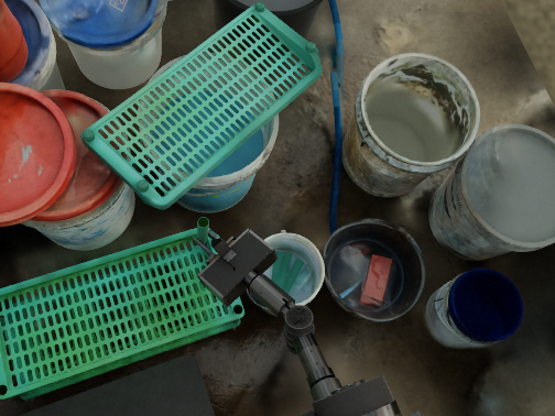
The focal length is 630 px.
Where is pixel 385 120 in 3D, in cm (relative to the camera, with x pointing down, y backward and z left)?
(-26.1, -188.2, -32.3)

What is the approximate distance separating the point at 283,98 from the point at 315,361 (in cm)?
60.3

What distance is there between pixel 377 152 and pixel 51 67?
2.610ft

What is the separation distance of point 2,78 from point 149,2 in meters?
0.421

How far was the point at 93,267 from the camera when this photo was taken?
146.0 cm

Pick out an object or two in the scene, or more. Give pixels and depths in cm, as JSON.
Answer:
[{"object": "dark grey bucket", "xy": [360, 237], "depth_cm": 169.9}]

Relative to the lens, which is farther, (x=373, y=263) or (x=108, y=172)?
(x=373, y=263)

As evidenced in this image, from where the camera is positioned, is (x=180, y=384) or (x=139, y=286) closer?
(x=139, y=286)

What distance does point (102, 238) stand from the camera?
161.4 cm

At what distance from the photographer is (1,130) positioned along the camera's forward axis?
1.349 m

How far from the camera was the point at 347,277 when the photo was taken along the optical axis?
5.573 feet

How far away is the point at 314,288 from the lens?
1.632m

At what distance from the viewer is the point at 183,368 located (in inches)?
62.52

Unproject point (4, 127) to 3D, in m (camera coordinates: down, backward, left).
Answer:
(-0.172, -1.352, 0.580)

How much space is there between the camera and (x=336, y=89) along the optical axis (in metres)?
1.878

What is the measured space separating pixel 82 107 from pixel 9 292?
44.3 centimetres

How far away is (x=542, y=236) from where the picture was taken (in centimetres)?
151.5

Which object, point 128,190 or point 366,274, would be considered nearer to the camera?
point 128,190
